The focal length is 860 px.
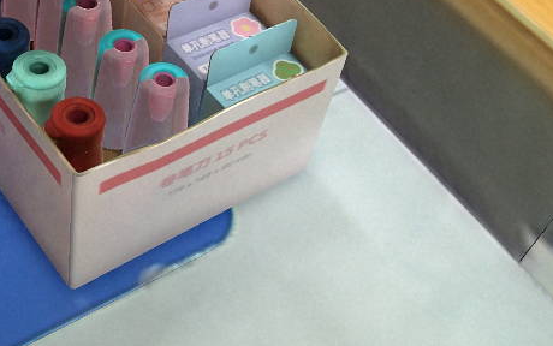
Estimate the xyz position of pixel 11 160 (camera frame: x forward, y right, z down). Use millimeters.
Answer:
(389, -122, -6)

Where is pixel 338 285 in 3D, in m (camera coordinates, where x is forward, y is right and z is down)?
(0.436, 0.031, 0.057)

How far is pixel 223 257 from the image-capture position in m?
0.431

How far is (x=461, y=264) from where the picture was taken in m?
0.462

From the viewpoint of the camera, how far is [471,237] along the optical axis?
476mm

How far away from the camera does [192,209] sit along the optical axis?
1.382ft

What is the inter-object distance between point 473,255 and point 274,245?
11.0 cm

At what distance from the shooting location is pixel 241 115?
1.256ft

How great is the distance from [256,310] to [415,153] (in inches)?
5.84

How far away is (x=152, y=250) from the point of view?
424 mm

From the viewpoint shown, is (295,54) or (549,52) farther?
(295,54)

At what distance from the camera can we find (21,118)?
1.158 ft

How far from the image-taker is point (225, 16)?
1.471 ft

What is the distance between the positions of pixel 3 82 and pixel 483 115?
0.797 ft

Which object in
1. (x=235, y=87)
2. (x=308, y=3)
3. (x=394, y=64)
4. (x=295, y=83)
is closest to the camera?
(x=295, y=83)

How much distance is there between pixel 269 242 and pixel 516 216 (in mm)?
132

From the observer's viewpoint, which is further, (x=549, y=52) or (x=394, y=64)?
(x=394, y=64)

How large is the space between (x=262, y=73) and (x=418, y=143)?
0.383ft

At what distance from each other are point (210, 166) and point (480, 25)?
15.3 cm

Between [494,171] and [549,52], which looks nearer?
[549,52]

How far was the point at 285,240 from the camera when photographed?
1.464 ft

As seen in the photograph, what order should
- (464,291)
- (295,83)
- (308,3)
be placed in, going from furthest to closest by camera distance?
(308,3) → (464,291) → (295,83)

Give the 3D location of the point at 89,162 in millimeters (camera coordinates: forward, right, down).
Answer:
(392, -86, -5)
